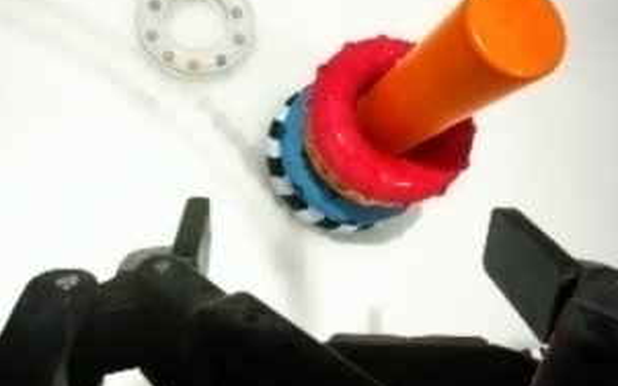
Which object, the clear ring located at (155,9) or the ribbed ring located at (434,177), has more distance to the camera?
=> clear ring
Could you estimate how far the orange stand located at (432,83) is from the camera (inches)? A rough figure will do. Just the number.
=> 8
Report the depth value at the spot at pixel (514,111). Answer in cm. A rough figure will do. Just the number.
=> 42
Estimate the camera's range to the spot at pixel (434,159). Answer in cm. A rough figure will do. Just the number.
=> 27
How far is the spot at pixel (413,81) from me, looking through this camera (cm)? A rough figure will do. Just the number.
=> 22
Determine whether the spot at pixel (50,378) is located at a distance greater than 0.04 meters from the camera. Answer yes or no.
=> yes
